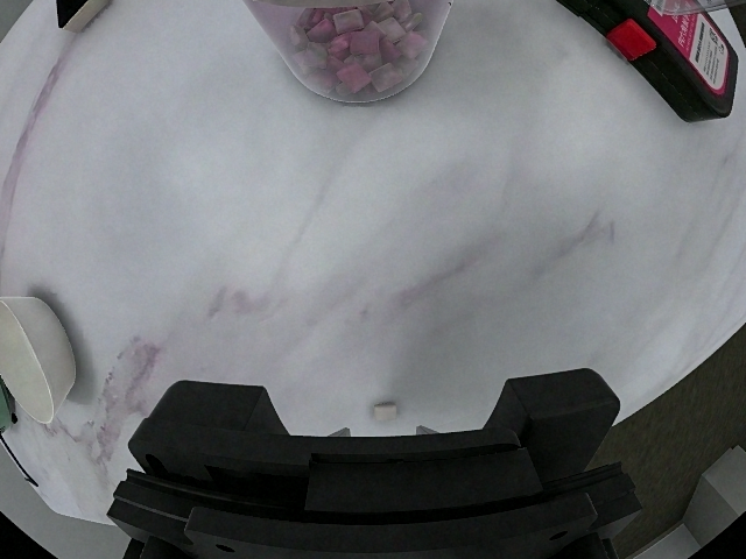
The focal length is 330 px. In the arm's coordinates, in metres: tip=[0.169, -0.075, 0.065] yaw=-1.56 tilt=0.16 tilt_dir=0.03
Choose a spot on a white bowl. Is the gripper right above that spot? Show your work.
White bowl: pixel (36, 354)
Going straight down, the gripper lands at: (381, 382)
Error right in the picture ≈ -0.259 m
Error up in the picture ≈ 0.028 m
Picture right, in the arm's axes = (cos(yaw), sin(yaw)) = (cos(-1.56), sin(-1.56)) = (0.011, -1.000)
Picture up, in the arm's axes = (-sin(yaw), cos(yaw)) = (1.000, 0.011)
Move = error right × picture right + error up × picture up = -0.259 × (0.011, -1.000) + 0.028 × (1.000, 0.011) = (0.025, 0.259) m
Target = tip + move = (0.169, -0.075) + (0.025, 0.259) = (0.194, 0.184) m
Distance to move = √(0.025² + 0.259²) = 0.260 m
Lined up (within 0.02 m)? 0.260 ≥ 0.02, so no
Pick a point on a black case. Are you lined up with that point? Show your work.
Black case: pixel (670, 71)
Going straight down, the gripper lands at: (381, 382)
Error right in the picture ≈ 0.196 m
Error up in the picture ≈ 0.207 m
Picture right, in the arm's axes = (cos(yaw), sin(yaw)) = (cos(-1.56), sin(-1.56)) = (0.011, -1.000)
Picture up, in the arm's axes = (-sin(yaw), cos(yaw)) = (1.000, 0.011)
Move = error right × picture right + error up × picture up = 0.196 × (0.011, -1.000) + 0.207 × (1.000, 0.011) = (0.209, -0.194) m
Target = tip + move = (0.169, -0.075) + (0.209, -0.194) = (0.378, -0.269) m
Distance to move = √(0.209² + (-0.194)²) = 0.285 m
Lined up (within 0.02 m)? 0.285 ≥ 0.02, so no
